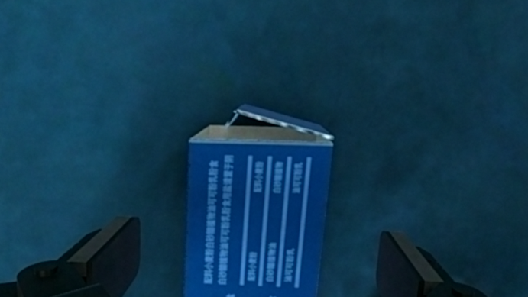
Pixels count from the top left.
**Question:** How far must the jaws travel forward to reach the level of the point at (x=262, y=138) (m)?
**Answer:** 0.044 m ahead.

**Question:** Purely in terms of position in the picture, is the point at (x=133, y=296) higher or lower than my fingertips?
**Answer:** The point at (x=133, y=296) is lower in the picture.

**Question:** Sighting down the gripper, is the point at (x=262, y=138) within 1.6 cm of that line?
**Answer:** no

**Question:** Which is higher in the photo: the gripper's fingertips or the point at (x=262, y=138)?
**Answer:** The point at (x=262, y=138) is higher in the photo.

